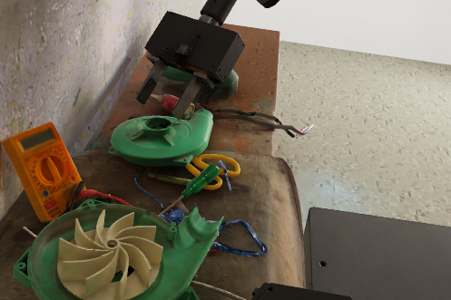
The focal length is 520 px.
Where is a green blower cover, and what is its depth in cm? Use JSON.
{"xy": [170, 139], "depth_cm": 86.5}
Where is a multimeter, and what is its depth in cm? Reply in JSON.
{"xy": [44, 179], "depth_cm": 70.4}
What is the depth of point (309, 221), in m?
0.965
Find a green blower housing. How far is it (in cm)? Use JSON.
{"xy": [144, 276], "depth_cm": 51.7}
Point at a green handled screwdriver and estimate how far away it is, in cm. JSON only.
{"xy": [204, 176], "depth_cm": 79.8}
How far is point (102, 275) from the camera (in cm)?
49.2
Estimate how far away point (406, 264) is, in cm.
89.7
